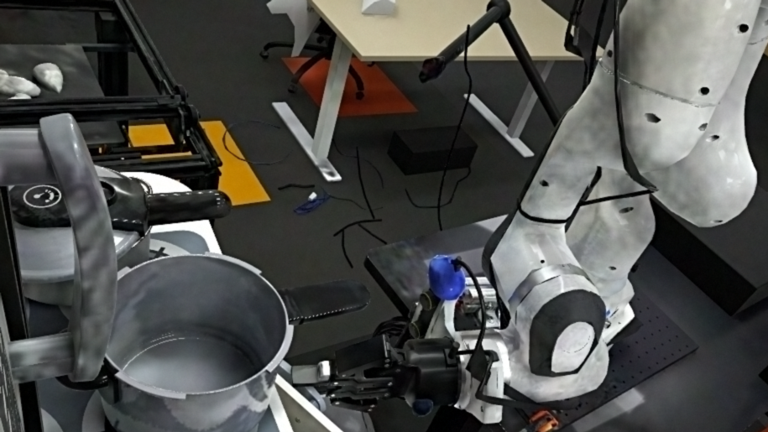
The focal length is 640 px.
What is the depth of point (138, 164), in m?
0.713
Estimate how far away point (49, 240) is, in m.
0.463
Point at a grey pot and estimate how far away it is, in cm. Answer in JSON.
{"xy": [162, 351], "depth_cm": 49.9}
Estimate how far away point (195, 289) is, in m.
0.490
